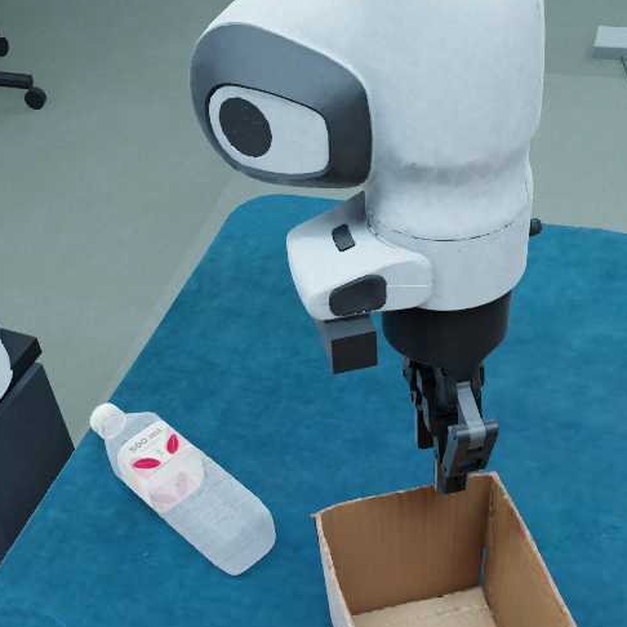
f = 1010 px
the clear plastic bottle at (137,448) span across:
3 inches.
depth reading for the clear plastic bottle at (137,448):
35 inches.
